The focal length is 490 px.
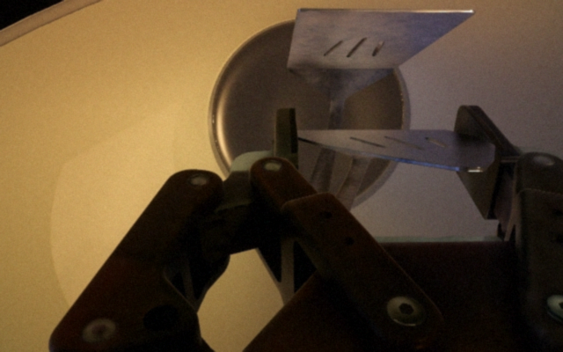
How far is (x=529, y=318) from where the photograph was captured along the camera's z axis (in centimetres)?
7.7

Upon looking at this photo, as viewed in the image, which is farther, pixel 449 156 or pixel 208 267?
pixel 208 267

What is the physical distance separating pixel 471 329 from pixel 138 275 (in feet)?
0.193

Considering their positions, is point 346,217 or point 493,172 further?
point 493,172

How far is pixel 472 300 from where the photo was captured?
8.6 cm

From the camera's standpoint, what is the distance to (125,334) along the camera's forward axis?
78 millimetres

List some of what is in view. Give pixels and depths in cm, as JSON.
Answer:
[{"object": "metal utensil", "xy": [416, 36], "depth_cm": 17.5}]

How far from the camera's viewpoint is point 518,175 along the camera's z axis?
0.120 metres

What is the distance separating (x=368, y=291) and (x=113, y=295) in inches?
1.74

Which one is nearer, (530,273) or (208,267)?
(530,273)

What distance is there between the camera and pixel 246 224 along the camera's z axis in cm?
12.3

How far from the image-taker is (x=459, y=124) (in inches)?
6.43

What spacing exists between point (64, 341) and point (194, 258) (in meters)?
0.049

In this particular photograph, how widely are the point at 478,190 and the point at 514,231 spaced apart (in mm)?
42

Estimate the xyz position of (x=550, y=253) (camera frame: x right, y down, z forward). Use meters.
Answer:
(0.048, 0.014, 0.088)

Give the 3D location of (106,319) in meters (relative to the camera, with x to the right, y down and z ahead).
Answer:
(-0.029, 0.024, 0.081)

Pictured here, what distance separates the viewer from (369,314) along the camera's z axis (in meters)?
0.076

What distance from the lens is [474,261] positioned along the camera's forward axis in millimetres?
95
